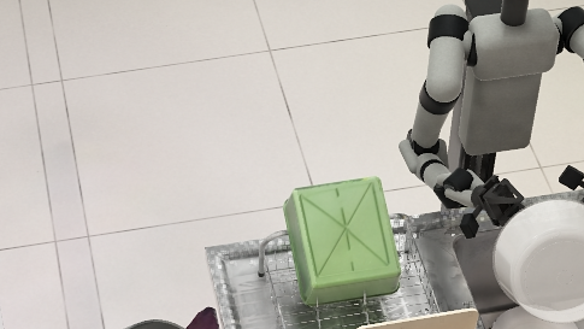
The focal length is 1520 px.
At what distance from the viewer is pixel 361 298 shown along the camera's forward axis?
3452mm

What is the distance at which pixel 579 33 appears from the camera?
11.873 feet

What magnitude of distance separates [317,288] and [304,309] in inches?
7.43

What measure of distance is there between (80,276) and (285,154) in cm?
84.4

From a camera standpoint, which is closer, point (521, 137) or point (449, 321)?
point (449, 321)

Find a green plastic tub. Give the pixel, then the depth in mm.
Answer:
(343,258), 3374 mm

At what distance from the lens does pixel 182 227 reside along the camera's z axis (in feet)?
16.079

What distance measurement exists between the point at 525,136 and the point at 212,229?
1.359 m

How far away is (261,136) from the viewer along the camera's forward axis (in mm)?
5193

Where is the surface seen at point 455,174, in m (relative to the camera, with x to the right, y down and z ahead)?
(0.369, 0.022, 3.476)

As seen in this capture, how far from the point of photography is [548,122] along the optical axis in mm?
5257

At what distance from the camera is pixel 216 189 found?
501.8cm

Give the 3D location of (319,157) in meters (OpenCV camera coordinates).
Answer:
(0.092, -0.024, 5.128)

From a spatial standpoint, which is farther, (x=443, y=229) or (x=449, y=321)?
(x=443, y=229)

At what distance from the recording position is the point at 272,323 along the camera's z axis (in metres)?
3.494

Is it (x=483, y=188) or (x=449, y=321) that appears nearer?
(x=449, y=321)

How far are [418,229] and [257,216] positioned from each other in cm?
130.7

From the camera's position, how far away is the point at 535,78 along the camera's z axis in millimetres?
3722
